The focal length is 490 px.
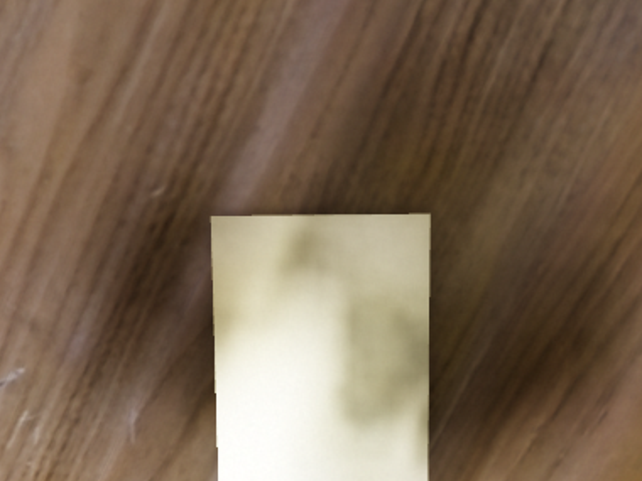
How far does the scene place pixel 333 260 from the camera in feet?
0.596

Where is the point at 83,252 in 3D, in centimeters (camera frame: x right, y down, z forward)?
(-9.1, 0.5, 18.6)

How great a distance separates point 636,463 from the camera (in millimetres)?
186

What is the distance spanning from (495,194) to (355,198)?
0.051 meters

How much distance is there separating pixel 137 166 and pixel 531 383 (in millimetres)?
169

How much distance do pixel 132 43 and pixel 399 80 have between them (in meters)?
0.099

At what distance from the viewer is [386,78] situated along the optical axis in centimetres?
17.9

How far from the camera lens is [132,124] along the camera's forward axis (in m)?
0.183

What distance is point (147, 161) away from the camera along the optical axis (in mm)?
183

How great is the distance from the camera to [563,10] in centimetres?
17.6

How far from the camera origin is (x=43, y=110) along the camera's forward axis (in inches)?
7.21

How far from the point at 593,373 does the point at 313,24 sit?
0.541ft

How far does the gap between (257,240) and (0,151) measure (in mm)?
104

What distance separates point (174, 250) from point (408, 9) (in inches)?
4.81

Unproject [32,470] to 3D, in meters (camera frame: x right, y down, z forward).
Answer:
(-0.116, 0.093, 0.193)

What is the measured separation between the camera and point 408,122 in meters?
0.180

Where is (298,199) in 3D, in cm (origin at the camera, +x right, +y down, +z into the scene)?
(-0.9, -1.5, 18.3)

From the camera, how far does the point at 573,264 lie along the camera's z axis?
18.2cm
